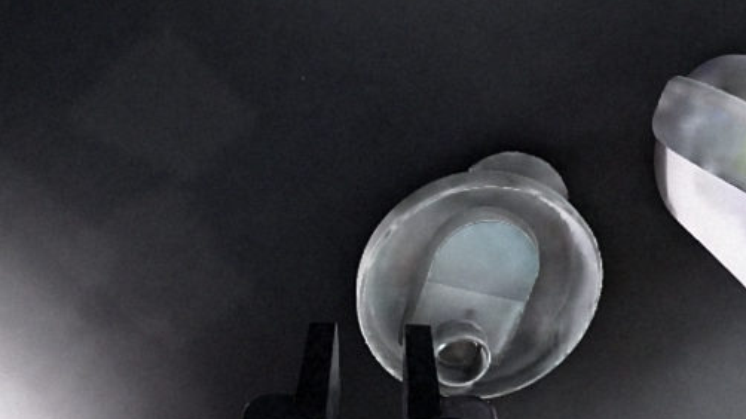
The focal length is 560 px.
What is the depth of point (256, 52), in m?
0.17
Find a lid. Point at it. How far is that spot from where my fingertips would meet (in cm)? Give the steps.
Where the fingertips would meet: pixel (370, 352), depth ≈ 14.6 cm
Lid: pixel (517, 275), depth ≈ 19.2 cm
Forward = object depth - fingertip depth = 19.2 - 14.6 = 4.6 cm
Right of the fingertips ≈ 5.2 cm
Down from the fingertips ≈ -1.4 cm
Total distance = sqrt(forward^2 + right^2 + down^2) = sqrt(4.6^2 + 5.2^2 + (-1.4)^2) = 7.1 cm
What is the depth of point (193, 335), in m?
0.21
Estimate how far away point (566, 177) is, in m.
0.19
